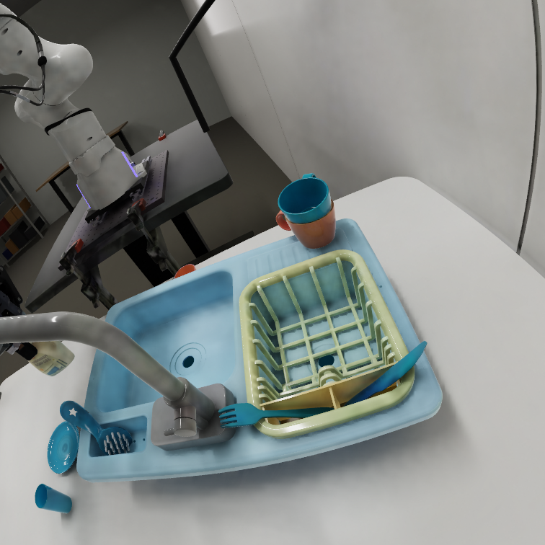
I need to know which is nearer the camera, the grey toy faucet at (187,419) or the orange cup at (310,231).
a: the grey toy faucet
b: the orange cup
a

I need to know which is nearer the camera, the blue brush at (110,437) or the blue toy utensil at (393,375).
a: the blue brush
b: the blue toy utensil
b

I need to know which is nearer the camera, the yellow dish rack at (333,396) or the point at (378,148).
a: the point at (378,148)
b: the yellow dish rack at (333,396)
b

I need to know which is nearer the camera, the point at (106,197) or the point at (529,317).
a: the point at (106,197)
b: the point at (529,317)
b

